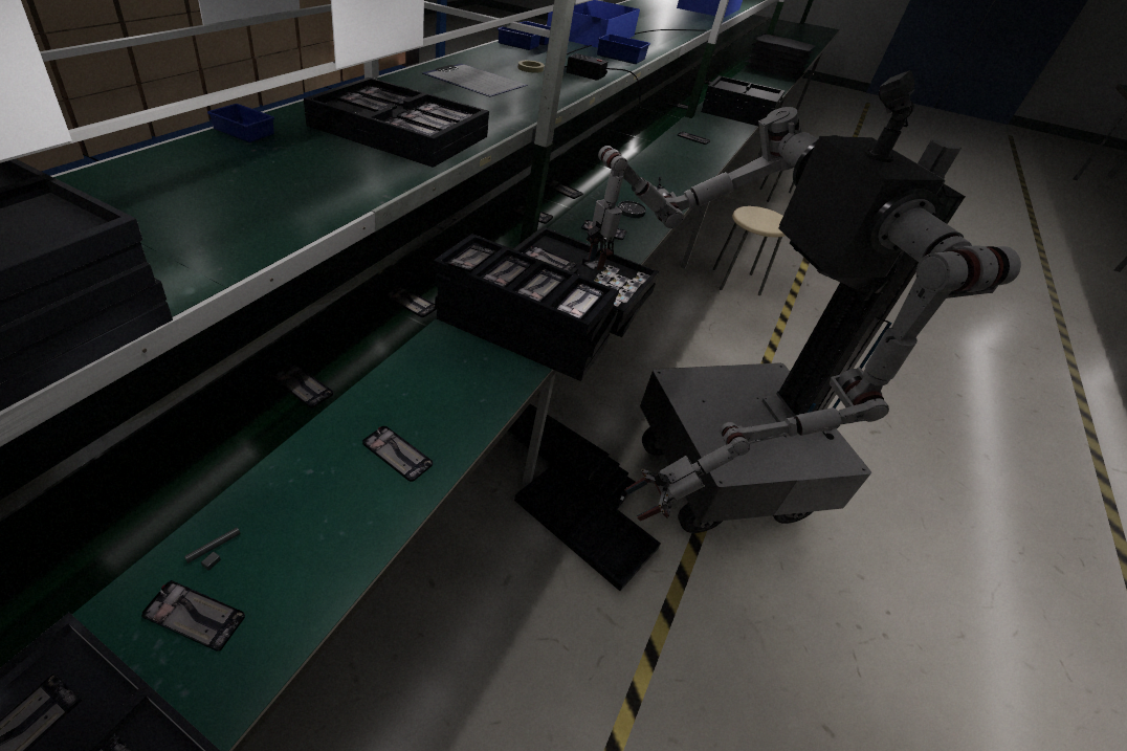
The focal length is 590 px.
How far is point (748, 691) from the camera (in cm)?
178.4
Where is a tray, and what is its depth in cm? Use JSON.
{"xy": [602, 526], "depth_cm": 216.4}
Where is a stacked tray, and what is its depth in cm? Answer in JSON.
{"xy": [517, 324], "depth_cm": 166.2}
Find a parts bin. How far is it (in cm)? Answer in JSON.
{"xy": [241, 128], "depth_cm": 155.5}
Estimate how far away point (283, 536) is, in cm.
121.0
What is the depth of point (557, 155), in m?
2.905
